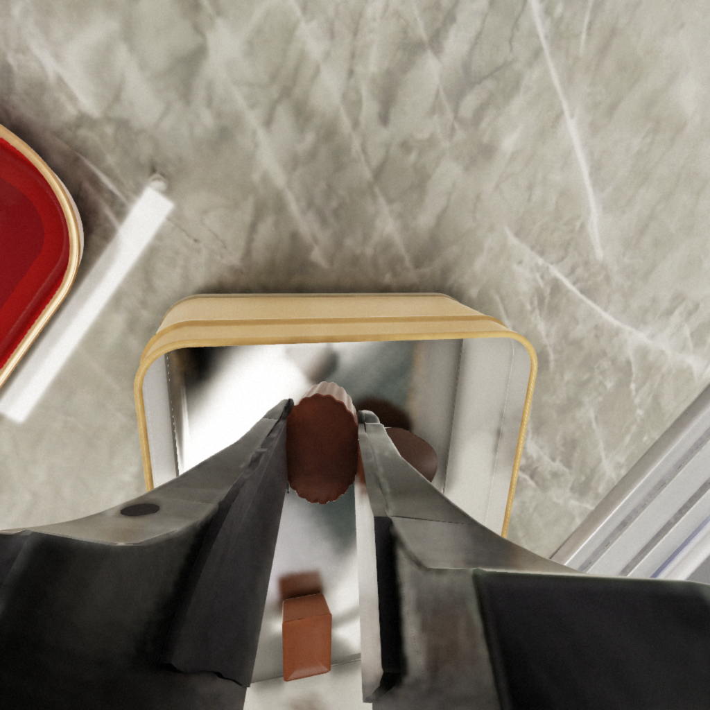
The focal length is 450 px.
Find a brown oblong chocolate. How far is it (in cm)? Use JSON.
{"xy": [327, 418], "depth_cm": 12.9}
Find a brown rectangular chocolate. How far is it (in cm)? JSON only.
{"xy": [316, 649], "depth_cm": 20.2}
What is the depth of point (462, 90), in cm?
15.5
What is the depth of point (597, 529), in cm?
24.5
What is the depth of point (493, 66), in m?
0.155
